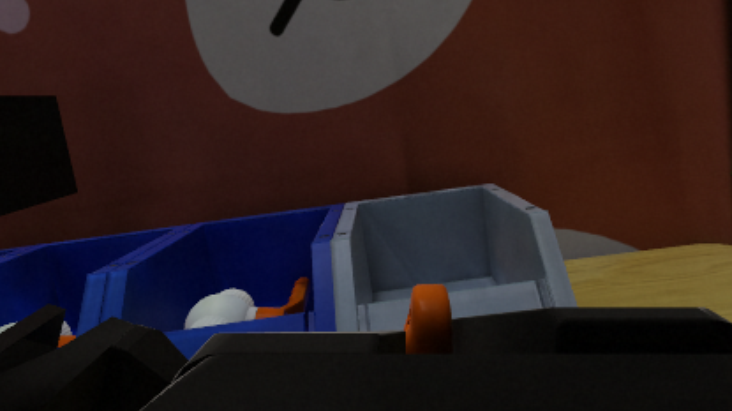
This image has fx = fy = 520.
- lens-to-pixel (542, 233) distance: 27.9 centimetres
- distance from pixel (16, 279) to pixel (43, 337): 26.6 centimetres
- farther one between pixel (43, 337) and pixel (574, 263): pixel (574, 263)
- pixel (16, 279) depth value: 39.0 centimetres
- pixel (295, 302) depth from viewpoint: 36.5 centimetres
